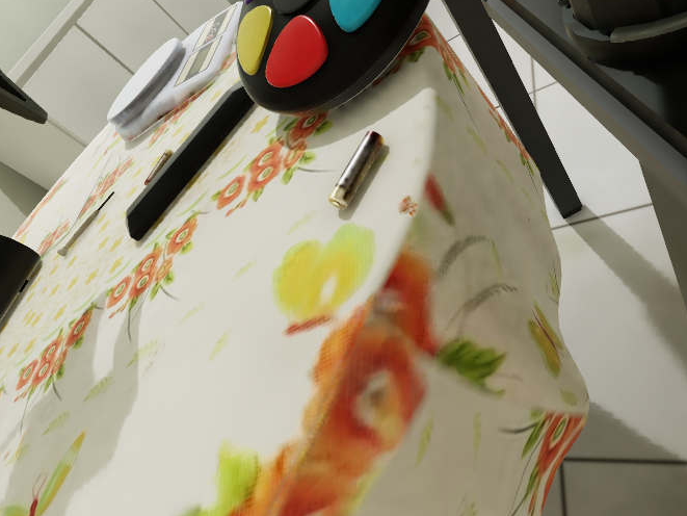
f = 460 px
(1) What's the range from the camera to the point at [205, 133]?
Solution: about 0.384m
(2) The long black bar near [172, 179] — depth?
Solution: about 0.383m
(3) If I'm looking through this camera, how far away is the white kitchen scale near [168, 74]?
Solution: about 0.582m
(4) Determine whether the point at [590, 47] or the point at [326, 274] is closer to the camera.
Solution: the point at [590, 47]
